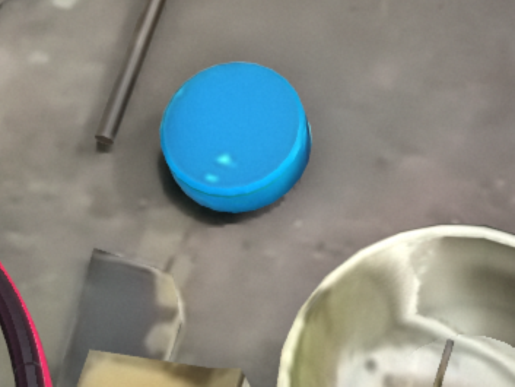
The estimated width of the blue plastic cap is 3.1 centimetres.
Relative to the camera, the dark curved handles @ (15, 327) sits at a depth of 64.3 centimetres.
